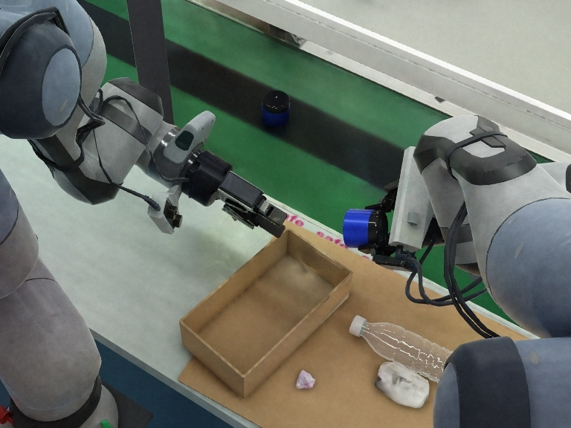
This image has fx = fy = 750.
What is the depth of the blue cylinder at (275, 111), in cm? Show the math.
Real size ≈ 7.7 cm
Endpoints: (275, 90), (275, 127)
Size in pixels = 127 − 90 = 37 px
Distance = focal length × real size / size in pixels = 750 × 7.7 / 37 = 156.1 cm
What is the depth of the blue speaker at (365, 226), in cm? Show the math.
Real size ≈ 5.3 cm
Endpoints: (365, 209), (365, 244)
Size in pixels = 244 − 209 = 35 px
Distance = focal length × real size / size in pixels = 750 × 5.3 / 35 = 113.6 cm
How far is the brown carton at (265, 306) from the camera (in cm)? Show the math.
Real size ≈ 27.5 cm
Endpoints: (206, 365), (322, 251)
Size in pixels = √((322 − 206)² + (365 − 251)²) = 163 px
Distance = focal length × real size / size in pixels = 750 × 27.5 / 163 = 126.5 cm
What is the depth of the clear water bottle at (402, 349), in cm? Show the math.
Real size ≈ 5.6 cm
Endpoints: (396, 362), (411, 331)
Size in pixels = √((411 − 396)² + (362 − 331)²) = 34 px
Distance = focal length × real size / size in pixels = 750 × 5.6 / 34 = 123.5 cm
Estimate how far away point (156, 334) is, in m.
1.25
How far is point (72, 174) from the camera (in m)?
0.95
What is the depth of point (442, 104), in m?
1.62
